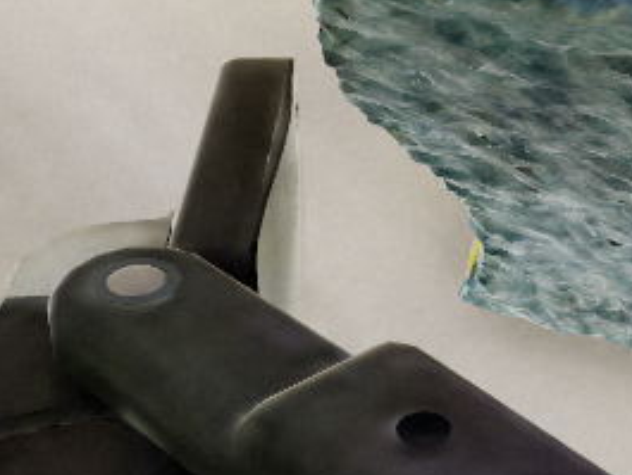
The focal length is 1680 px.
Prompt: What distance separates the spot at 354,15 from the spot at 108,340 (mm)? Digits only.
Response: 40

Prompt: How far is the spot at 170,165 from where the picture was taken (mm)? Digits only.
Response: 255

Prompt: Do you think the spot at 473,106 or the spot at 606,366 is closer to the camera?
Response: spot at 473,106

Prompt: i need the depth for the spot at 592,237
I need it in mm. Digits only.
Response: 185

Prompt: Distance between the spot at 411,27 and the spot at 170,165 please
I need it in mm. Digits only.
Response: 123

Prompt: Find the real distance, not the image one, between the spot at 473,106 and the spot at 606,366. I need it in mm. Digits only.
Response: 101

